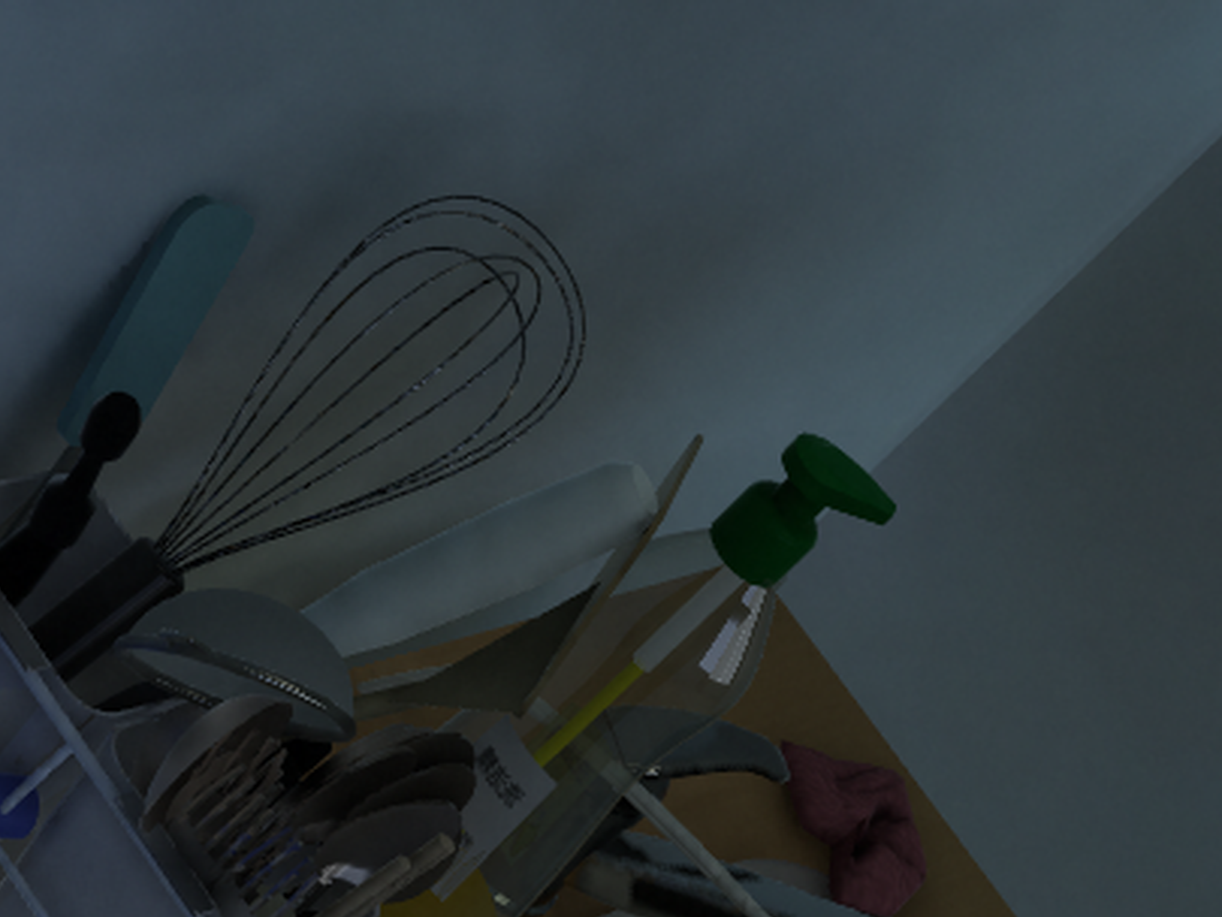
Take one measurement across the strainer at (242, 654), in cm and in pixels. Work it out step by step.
Physical size ≈ 7.1 cm
Endpoints: (138, 620), (352, 691)
Apparent size = sqrt((352 - 138)^2 + (691 - 620)^2) = 225 px
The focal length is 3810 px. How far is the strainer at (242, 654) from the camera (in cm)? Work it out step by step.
Depth = focal length * physical size / apparent size = 3810 * 7.1 / 225 = 120.2 cm
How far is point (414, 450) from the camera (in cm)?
161.8
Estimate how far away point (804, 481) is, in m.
1.33
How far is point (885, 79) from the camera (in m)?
1.59
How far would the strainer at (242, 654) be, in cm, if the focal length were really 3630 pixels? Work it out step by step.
Depth = focal length * physical size / apparent size = 3630 * 7.1 / 225 = 114.5 cm
